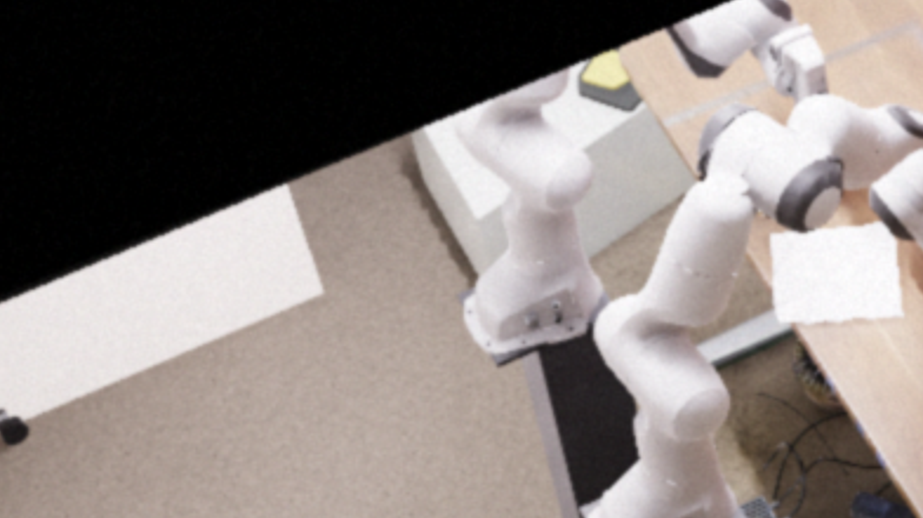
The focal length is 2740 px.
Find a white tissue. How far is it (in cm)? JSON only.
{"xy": [865, 271], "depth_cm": 432.9}
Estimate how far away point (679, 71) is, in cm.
466.9
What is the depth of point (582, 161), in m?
4.06
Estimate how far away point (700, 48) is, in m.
4.25
